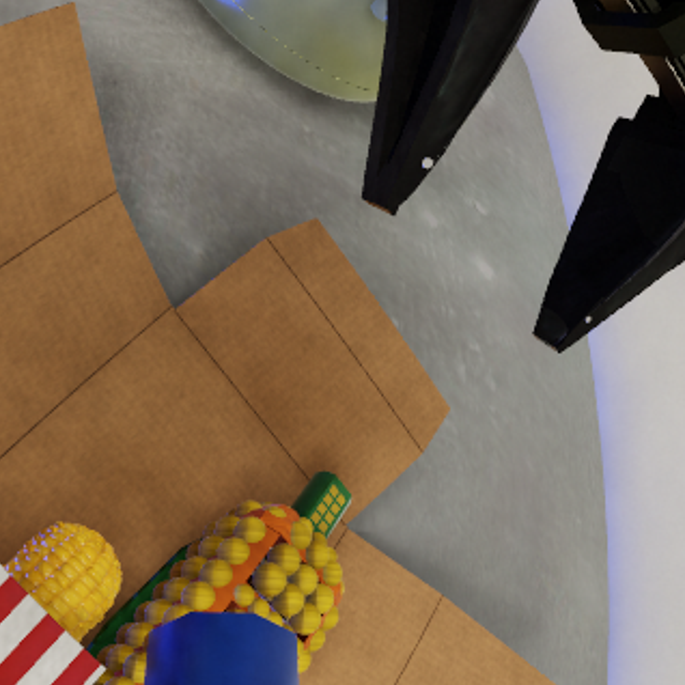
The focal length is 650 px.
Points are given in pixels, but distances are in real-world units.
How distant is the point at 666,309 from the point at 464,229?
0.249m

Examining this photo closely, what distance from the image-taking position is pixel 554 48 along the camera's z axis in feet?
2.660

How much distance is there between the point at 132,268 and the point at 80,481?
102mm

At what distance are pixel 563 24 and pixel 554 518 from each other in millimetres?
669

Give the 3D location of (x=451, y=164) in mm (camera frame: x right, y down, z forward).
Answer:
(100, -159, 566)

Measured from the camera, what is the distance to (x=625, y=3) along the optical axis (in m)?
0.132

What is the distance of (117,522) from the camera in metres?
0.258

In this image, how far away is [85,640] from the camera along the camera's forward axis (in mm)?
231

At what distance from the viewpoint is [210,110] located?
0.376m

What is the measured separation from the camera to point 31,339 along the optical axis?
24.4 cm

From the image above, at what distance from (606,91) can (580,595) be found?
1.916ft

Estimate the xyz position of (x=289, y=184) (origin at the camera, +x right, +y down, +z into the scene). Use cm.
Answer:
(-3.2, -10.1, 40.5)

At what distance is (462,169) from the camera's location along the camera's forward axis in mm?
578

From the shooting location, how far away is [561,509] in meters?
0.532

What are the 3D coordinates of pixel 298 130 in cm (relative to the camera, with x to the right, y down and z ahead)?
(-2.7, -14.6, 42.9)

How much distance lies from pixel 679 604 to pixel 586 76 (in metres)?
0.626

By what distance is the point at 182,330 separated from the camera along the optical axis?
1.023 feet
